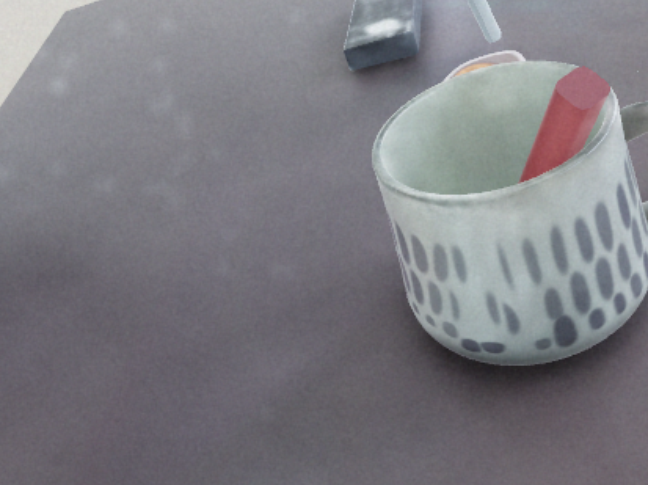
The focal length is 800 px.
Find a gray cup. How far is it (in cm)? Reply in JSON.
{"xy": [518, 244], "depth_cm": 28.8}
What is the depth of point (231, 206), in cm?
50.2
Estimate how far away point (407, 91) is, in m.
0.55
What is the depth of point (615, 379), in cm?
31.6
